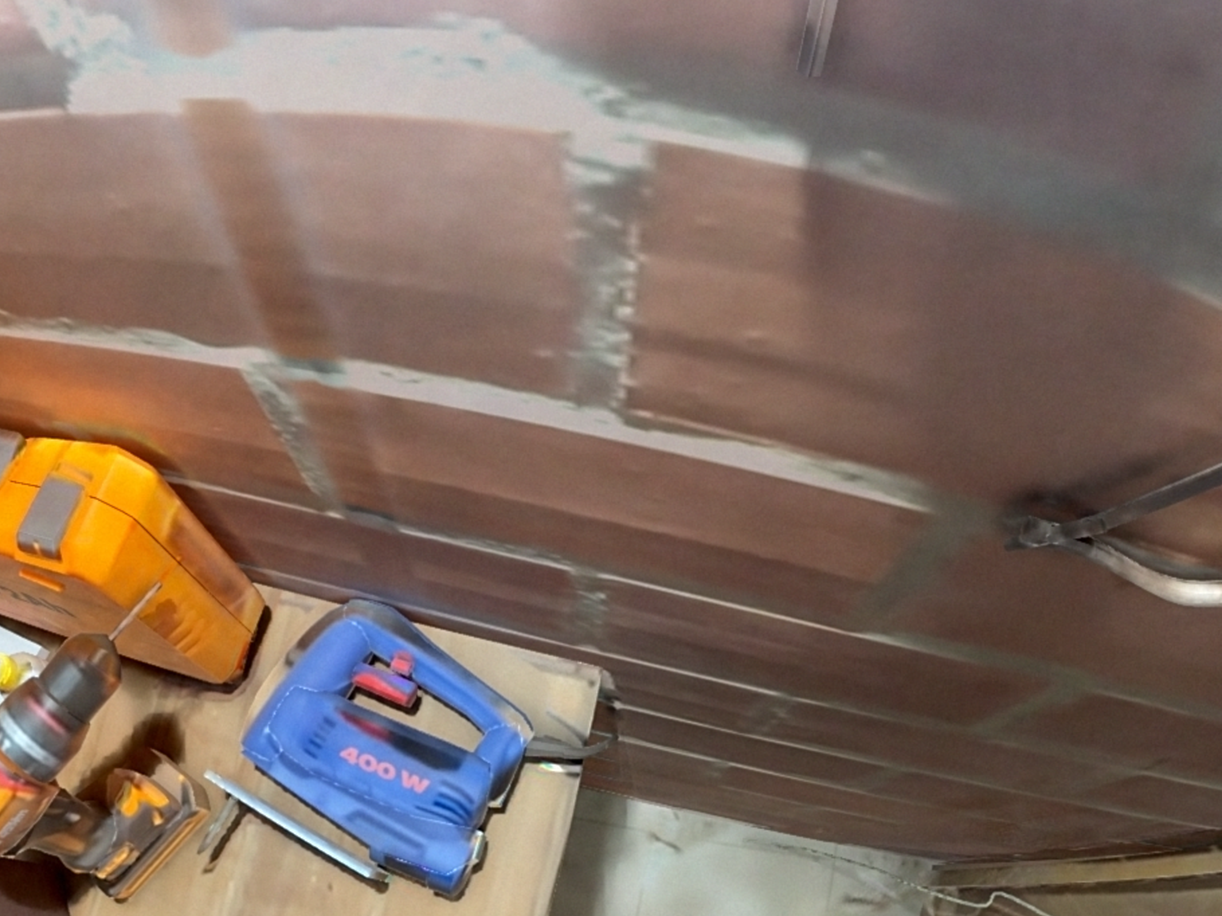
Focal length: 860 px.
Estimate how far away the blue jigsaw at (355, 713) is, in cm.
63.3
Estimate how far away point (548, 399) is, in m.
0.327
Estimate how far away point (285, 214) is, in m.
0.259
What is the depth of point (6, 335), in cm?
38.9
